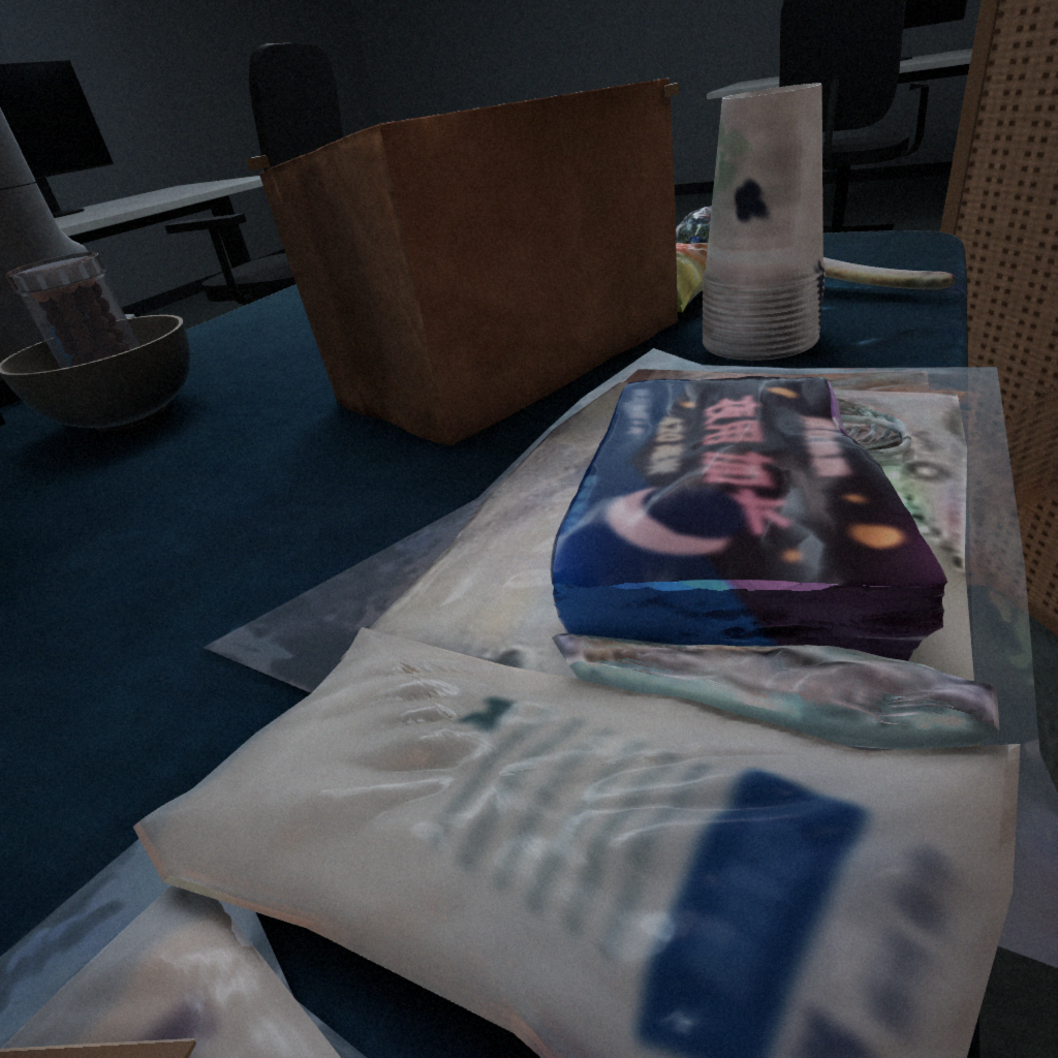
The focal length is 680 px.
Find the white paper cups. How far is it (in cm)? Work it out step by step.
Location: (773, 209)
Opposite edges: (710, 222), (822, 222)
Apparent span = 822 − 710 = 112 px
Real span ≈ 6.4 cm
Distance from the camera = focal length × real span / apparent span = 680 × 6.4 / 112 = 38.9 cm
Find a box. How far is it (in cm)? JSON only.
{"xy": [502, 297], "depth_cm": 38.4}
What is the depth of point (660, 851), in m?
0.14
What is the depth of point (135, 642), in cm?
27.9
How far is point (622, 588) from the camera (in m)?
0.20
